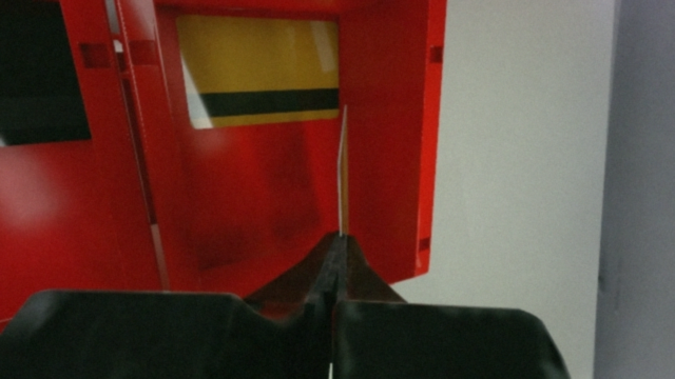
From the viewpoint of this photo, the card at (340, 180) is 0.123 m away.
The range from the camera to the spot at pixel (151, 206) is 0.193 m.
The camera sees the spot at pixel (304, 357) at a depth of 0.071 m.
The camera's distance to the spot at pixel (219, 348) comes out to 0.033 m.
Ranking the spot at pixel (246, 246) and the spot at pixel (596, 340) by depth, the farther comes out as the spot at pixel (596, 340).
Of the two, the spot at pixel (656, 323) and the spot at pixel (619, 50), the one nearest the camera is the spot at pixel (619, 50).
